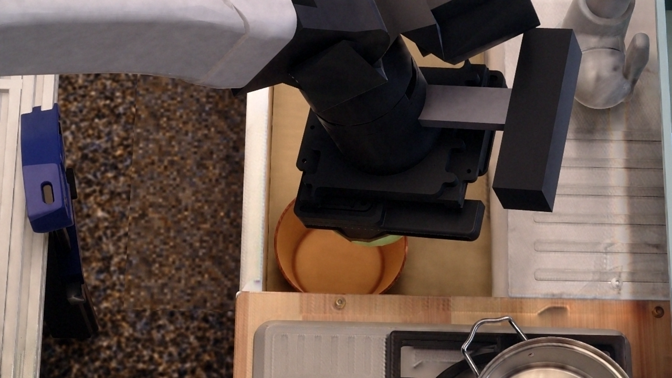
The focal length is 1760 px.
<question>which is nearer, pixel x=345, y=168 or pixel x=183, y=70</question>
<answer>Pixel x=183, y=70.</answer>
<question>how far away is pixel x=36, y=114 from pixel x=345, y=168
Give it in mm.</question>
<answer>226 millimeters.</answer>
<question>How much distance separates the camera from pixel x=594, y=85? Give it in mm.</question>
<answer>1033 millimeters.</answer>
<question>If I drew a straight line from pixel x=657, y=153 to pixel x=371, y=188, how long would it be? Give it in mm.</question>
<answer>242 millimeters.</answer>
